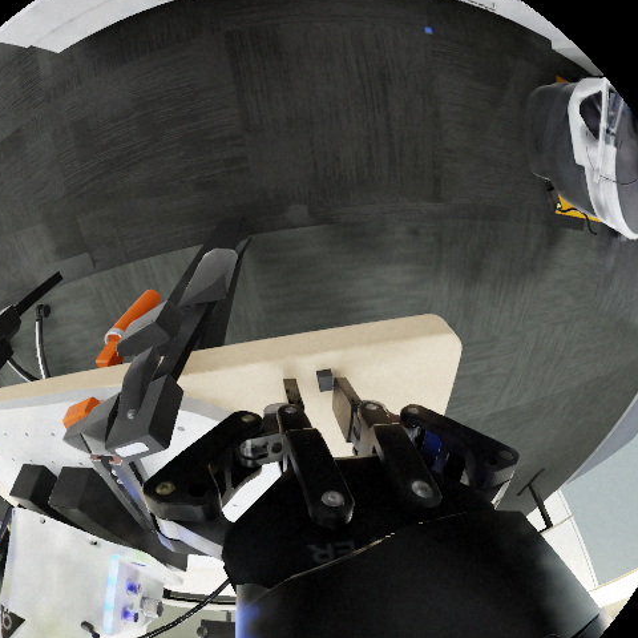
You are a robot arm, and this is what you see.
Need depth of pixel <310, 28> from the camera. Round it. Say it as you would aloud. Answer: fifty-six centimetres
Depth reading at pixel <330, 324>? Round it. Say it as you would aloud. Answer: one hundred eight centimetres
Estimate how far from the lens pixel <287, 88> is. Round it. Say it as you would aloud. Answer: sixty-six centimetres
